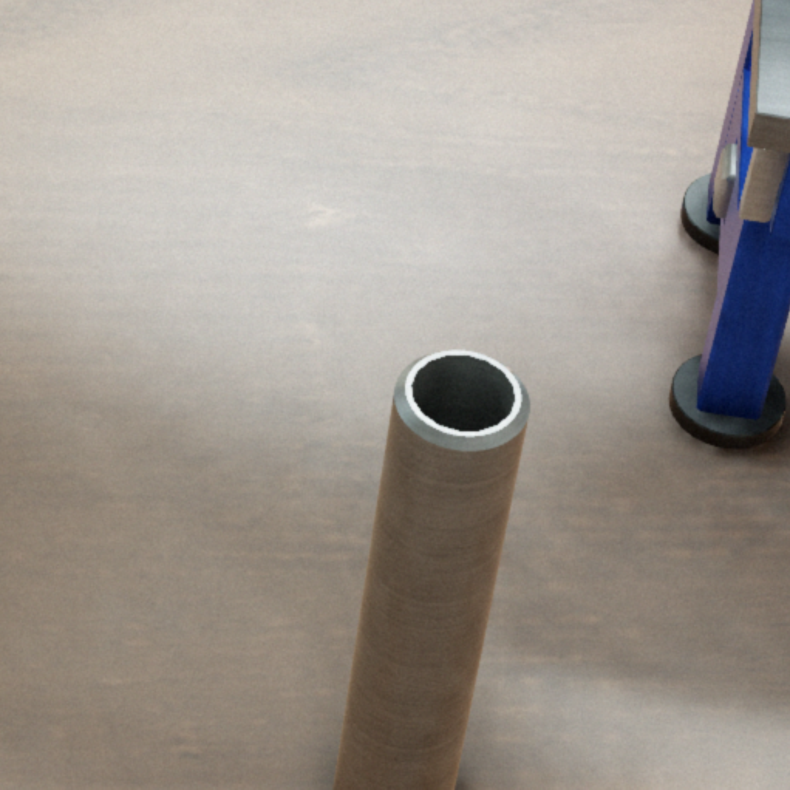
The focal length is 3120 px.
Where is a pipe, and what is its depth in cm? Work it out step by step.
Position in the image: (412, 554)
Endpoints: (368, 565), (494, 584)
Size in the image = sqrt((494 - 368)^2 + (584 - 565)^2) = 127 px
Real size: about 2.0 cm
Depth = focal length * real size / size in the image = 3120 * 2.0 / 127 = 49.1 cm
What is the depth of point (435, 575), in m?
0.467
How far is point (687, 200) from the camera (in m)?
0.631
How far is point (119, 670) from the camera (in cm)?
53.6
